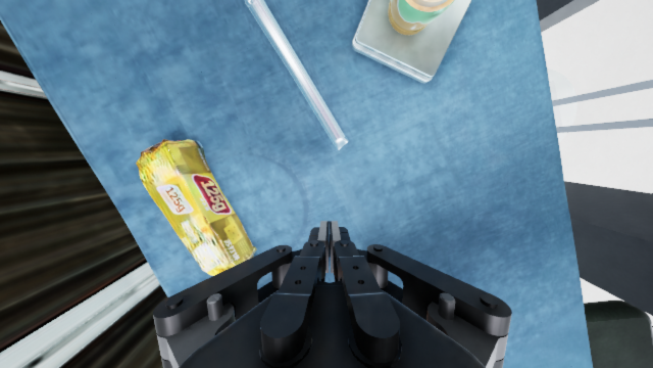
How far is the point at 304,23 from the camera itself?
0.23 m

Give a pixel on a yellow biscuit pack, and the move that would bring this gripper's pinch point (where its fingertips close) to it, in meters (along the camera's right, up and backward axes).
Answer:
(166, 163), offset (-0.181, 0.064, -0.065)

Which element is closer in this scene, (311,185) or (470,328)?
(470,328)

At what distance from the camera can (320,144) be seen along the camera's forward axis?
25.3 centimetres

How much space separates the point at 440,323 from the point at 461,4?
296 millimetres

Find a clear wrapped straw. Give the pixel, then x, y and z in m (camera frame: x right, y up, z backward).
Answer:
[283,42], at (-0.050, 0.164, -0.222)

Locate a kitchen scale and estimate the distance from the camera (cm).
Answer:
(430, 44), 21.3 cm

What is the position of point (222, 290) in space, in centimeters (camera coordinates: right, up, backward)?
(-4.1, -4.2, -7.6)

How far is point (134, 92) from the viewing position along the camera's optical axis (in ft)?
0.81

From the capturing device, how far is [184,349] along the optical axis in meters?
0.06

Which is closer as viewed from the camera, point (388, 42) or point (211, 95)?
point (388, 42)

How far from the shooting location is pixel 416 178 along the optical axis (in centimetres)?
25.9

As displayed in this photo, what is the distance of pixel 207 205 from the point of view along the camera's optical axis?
0.23 metres

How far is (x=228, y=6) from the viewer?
8.91 inches

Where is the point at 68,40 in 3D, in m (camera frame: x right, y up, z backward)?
(-0.316, 0.176, -0.235)

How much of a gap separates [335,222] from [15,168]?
539 mm

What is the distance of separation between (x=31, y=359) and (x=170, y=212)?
0.23m

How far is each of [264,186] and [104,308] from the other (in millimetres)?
317

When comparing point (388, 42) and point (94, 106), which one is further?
point (94, 106)

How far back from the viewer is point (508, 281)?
0.28 meters
